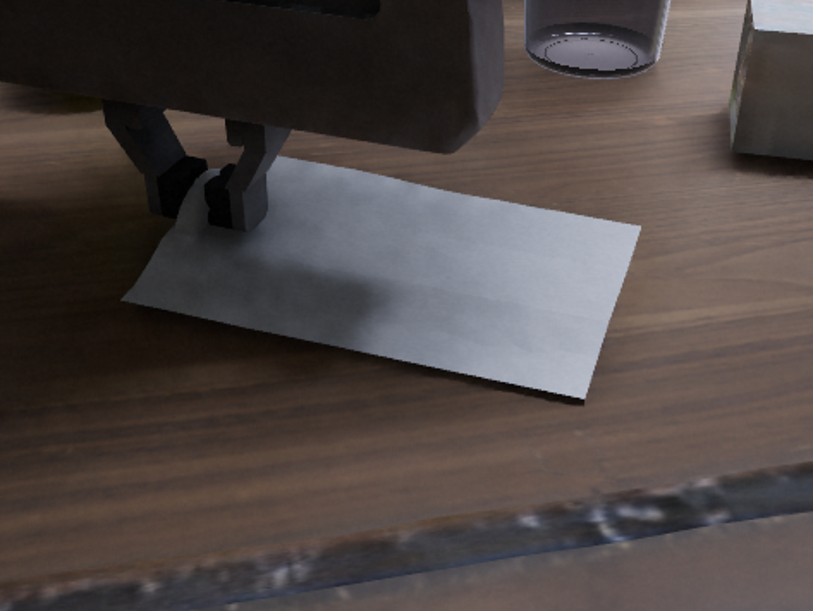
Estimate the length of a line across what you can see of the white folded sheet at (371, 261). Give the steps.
True size: about 14.7 cm
Endpoints: (177, 221), (611, 312)
Size in pixels = sqrt((611 - 177)^2 + (312 - 221)^2) = 443 px
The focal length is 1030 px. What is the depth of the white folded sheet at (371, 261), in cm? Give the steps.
Depth = focal length * true size / size in pixels = 1030 * 14.7 / 443 = 34.2 cm
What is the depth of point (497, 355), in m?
0.31
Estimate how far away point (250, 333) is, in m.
0.32
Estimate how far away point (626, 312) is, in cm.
33.1
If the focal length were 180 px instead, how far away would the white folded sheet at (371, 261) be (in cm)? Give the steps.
Depth = focal length * true size / size in pixels = 180 * 14.7 / 443 = 6.0 cm
